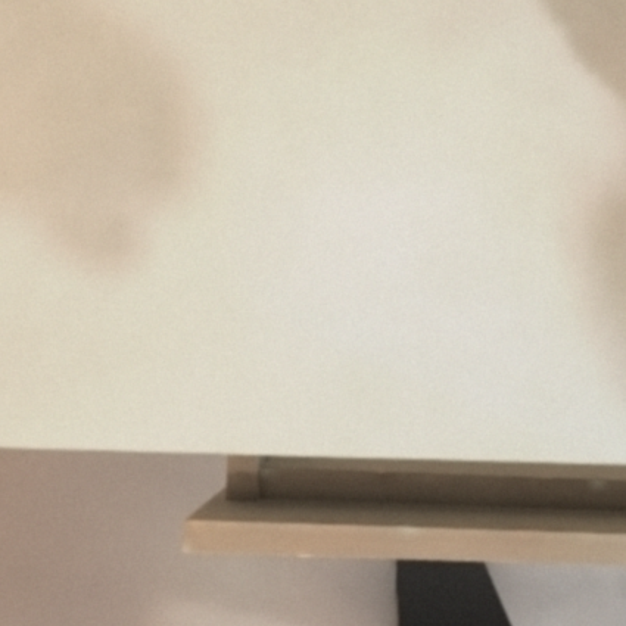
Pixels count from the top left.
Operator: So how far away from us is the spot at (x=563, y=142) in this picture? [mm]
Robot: ~230 millimeters
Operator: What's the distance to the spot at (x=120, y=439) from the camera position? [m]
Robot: ~0.244 meters
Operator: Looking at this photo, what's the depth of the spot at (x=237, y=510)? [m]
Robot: ~0.293 meters
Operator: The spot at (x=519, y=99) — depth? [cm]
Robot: ~23.3 centimeters
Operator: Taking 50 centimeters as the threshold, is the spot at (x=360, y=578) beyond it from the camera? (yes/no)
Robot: Yes
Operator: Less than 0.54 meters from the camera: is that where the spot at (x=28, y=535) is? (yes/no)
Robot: No
